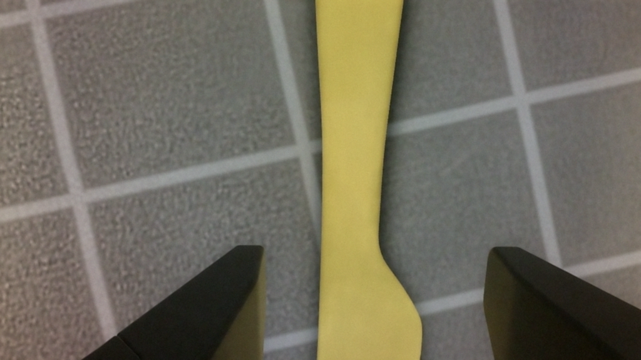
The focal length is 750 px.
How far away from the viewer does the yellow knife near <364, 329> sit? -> Estimated at 16 cm.
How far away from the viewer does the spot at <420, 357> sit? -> Estimated at 16 cm.
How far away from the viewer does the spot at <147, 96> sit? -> Estimated at 15 cm.
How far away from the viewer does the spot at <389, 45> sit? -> Estimated at 15 cm.
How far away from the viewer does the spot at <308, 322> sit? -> Estimated at 16 cm.
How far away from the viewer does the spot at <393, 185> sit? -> Estimated at 16 cm.
